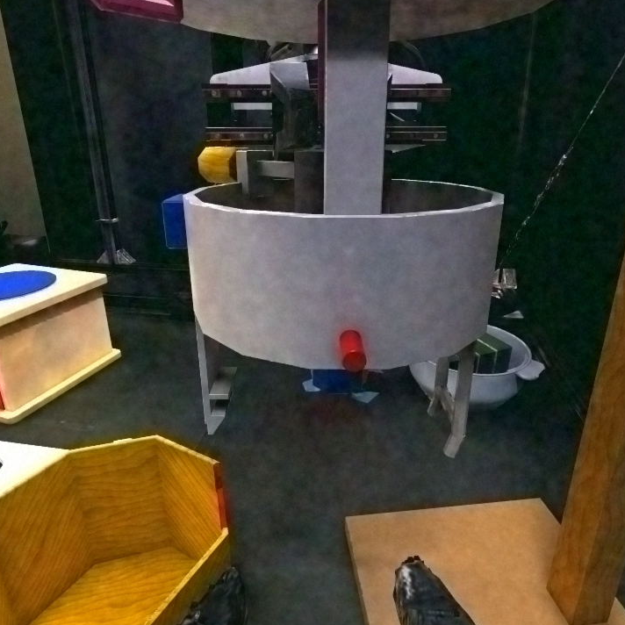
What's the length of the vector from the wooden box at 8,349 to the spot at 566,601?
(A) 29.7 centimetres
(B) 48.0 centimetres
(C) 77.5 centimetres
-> (B) 48.0 centimetres
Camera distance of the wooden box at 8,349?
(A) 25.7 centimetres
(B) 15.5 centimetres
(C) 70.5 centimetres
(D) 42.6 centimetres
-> (D) 42.6 centimetres
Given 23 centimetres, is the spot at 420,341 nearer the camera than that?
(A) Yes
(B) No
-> (A) Yes
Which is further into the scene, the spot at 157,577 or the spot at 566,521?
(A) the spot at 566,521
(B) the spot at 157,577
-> (B) the spot at 157,577
